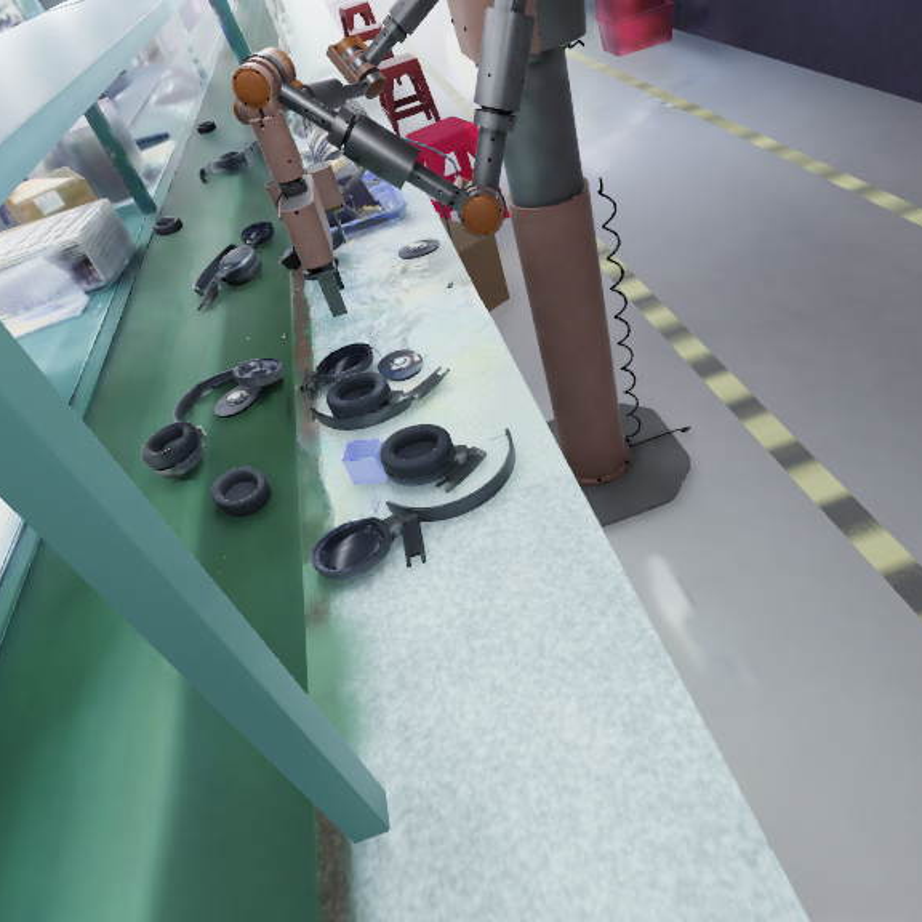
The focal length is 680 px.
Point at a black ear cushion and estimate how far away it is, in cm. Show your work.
Position in the image: (236, 490)
Endpoints: (217, 507), (265, 475)
Apparent span = sqrt((265 - 217)^2 + (507 - 475)^2) = 58 px
Physical span ≈ 8.1 cm
Depth = focal length * physical span / apparent span = 680 * 8.1 / 58 = 95.0 cm
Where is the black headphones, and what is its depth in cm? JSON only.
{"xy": [173, 440], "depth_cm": 113.7}
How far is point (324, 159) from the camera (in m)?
2.123
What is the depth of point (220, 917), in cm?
60.3
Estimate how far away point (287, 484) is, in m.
1.034
